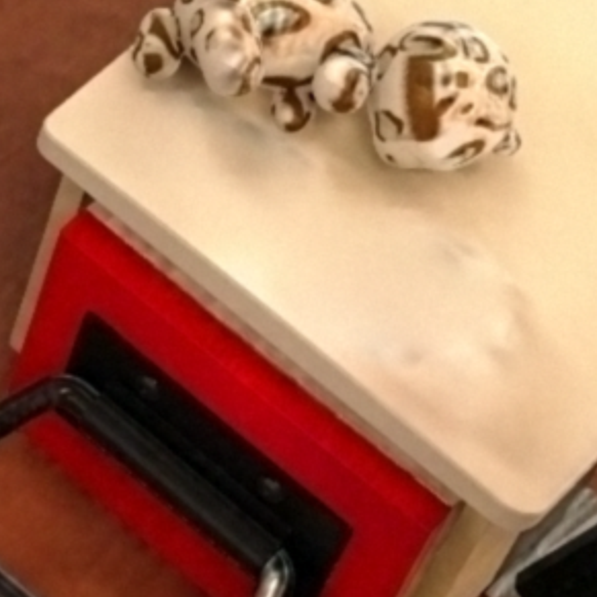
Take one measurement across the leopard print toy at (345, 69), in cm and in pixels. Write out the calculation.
Physical span ~ 9.1 cm
Endpoints: (149, 12), (512, 119)
Span in the image = sqrt((512 - 149)**2 + (119 - 12)**2) = 378 px
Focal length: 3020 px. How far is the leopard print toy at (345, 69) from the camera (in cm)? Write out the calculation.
Depth = focal length * physical span / span in the image = 3020 * 9.1 / 378 = 72.7 cm
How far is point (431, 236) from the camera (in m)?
0.72
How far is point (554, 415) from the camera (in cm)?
70.3
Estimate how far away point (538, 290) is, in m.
0.72
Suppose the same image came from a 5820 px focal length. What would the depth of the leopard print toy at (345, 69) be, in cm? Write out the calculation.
Depth = focal length * physical span / span in the image = 5820 * 9.1 / 378 = 140.1 cm
